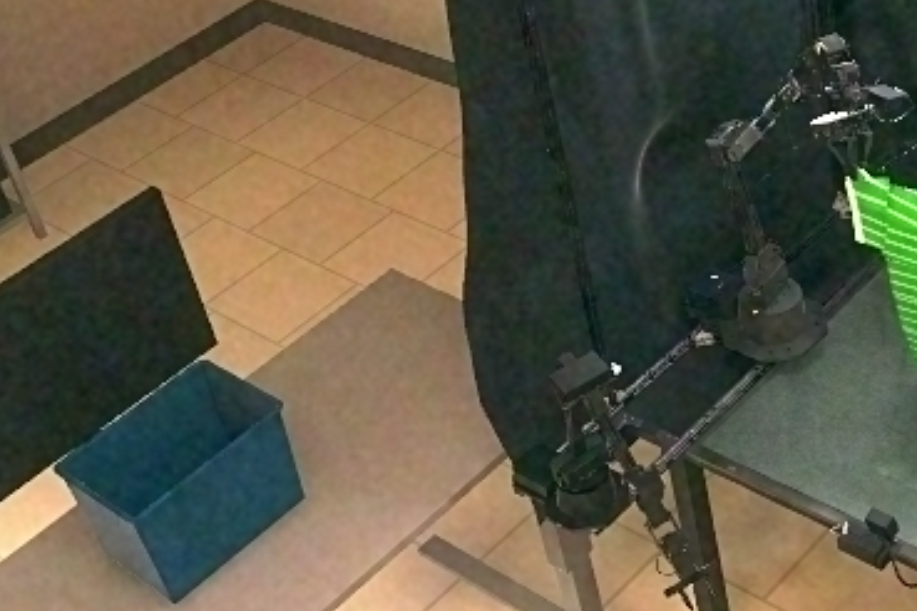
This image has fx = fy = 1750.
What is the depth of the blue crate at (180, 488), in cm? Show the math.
True size ≈ 43.5 cm
Edges: (99, 546), (282, 408)
Apparent size = √((282 - 99)² + (546 - 408)²) = 229 px
Depth = focal length · true size / apparent size = 1750 · 43.5 / 229 = 332.4 cm
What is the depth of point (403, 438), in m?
3.442
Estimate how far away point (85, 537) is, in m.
3.355
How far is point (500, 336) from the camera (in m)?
3.180
